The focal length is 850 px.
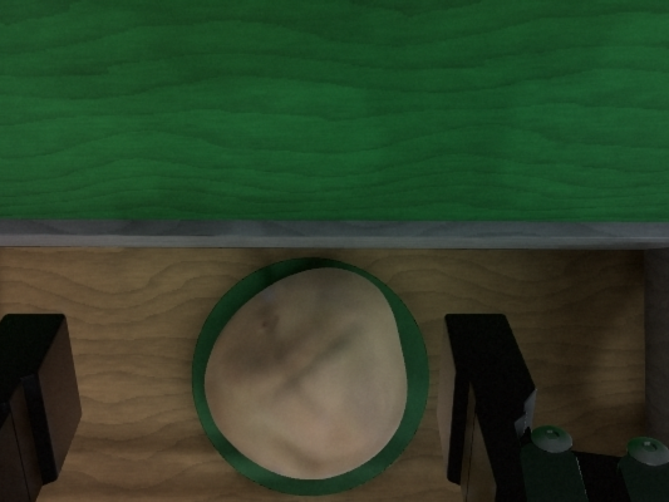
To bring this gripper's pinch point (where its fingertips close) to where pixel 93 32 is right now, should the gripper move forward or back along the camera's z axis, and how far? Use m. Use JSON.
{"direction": "forward", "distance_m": 0.022}

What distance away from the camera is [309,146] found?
0.166m

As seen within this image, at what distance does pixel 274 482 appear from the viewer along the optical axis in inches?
10.05

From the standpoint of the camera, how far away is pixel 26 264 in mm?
260

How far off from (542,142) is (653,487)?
9.0 cm

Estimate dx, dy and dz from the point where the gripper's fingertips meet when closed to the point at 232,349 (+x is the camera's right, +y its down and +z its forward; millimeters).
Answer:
(-18, 10, 117)

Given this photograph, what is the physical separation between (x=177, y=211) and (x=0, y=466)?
0.098 meters

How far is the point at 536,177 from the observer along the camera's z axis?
6.89 inches

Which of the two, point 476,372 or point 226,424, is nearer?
point 476,372

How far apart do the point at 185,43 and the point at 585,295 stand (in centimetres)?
16.4

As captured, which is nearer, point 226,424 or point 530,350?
point 226,424

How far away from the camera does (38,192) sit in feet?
0.593

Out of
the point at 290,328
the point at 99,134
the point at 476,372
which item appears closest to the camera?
the point at 476,372

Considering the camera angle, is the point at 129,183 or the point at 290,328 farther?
the point at 290,328

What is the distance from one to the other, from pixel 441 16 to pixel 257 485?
16.9cm

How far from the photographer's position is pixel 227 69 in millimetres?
146

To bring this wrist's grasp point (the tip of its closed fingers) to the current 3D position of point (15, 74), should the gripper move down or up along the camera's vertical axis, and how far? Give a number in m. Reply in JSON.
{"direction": "up", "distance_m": 0.047}

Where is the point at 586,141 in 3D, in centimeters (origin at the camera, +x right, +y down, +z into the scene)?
(4.9, -2.1, 16.4)

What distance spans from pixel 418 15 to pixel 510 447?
2.85 inches

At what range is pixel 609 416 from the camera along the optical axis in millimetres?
259

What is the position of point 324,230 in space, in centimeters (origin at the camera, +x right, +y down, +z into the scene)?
(-0.2, -0.5, 19.1)

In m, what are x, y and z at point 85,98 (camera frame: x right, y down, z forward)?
(-0.045, -0.028, 0.153)

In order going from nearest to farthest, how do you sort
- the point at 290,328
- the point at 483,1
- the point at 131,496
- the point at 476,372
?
the point at 476,372 < the point at 483,1 < the point at 290,328 < the point at 131,496

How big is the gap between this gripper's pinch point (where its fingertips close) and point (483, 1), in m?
0.067

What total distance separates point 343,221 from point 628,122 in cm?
6.4

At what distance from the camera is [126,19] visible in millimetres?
135

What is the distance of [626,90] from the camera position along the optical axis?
0.494 feet
